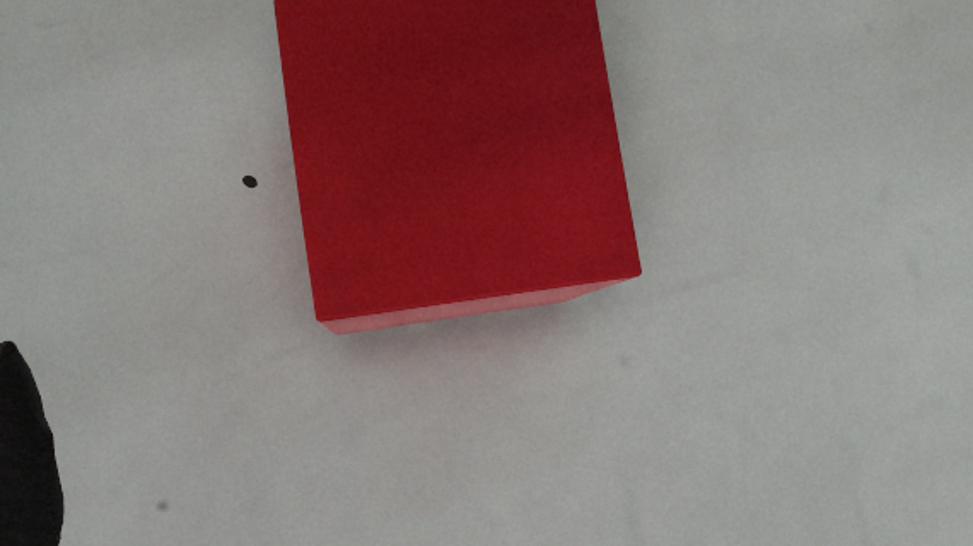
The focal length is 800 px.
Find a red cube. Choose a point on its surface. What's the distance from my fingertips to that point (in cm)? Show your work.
Where the fingertips would meet: pixel (526, 428), depth ≈ 7.3 cm
Red cube: pixel (501, 108), depth ≈ 12.2 cm
Forward = object depth - fingertip depth = 12.2 - 7.3 = 4.9 cm
Right of the fingertips ≈ 0.1 cm
Down from the fingertips ≈ -4.1 cm
Distance = √(forward² + right² + down²) = √(4.9² + 0.1² + (-4.1)²) = 6.4 cm
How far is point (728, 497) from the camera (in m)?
0.170
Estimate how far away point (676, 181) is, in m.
0.176
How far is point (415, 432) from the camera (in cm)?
16.6
